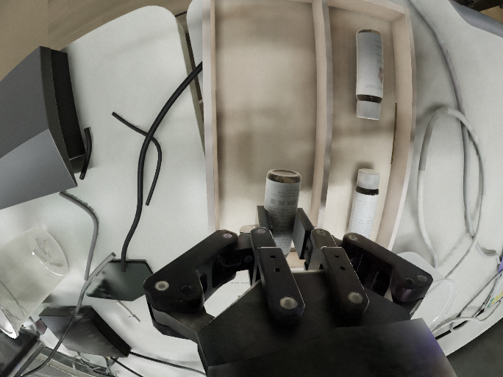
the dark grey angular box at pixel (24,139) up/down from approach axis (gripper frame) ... 6.9 cm up.
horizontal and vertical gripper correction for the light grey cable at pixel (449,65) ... 20.1 cm right and 15.6 cm up.
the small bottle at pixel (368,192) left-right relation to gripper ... Right.
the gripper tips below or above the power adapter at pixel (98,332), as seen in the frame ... Above.
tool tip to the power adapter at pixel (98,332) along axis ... 3.1 cm.
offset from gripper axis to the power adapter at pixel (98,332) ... 25.1 cm left and 24.1 cm down.
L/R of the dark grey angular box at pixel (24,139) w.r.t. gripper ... Left.
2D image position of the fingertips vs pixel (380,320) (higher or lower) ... Higher.
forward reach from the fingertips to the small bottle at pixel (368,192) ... 1.6 cm.
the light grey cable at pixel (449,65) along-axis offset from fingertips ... 3.4 cm.
